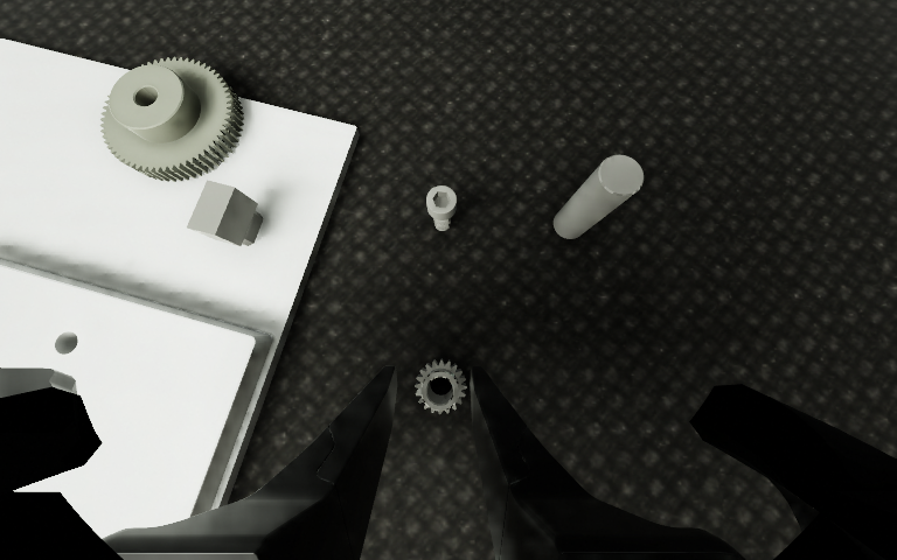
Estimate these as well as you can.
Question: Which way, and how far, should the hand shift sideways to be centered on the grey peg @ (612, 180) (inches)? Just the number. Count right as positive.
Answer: +2.5

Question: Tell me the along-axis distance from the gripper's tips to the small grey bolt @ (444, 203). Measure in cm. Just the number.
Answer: 4.4

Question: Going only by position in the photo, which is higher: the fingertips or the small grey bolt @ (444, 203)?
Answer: the small grey bolt @ (444, 203)

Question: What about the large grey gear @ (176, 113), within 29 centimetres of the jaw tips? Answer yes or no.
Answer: yes

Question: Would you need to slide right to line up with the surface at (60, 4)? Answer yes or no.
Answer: no

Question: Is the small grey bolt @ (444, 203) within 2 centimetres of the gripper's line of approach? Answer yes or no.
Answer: no

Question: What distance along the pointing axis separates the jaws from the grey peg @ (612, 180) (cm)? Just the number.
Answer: 2.2

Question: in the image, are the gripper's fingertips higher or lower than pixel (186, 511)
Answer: higher

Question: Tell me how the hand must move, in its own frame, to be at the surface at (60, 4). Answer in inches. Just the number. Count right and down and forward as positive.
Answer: -8.7, -6.0, +5.6

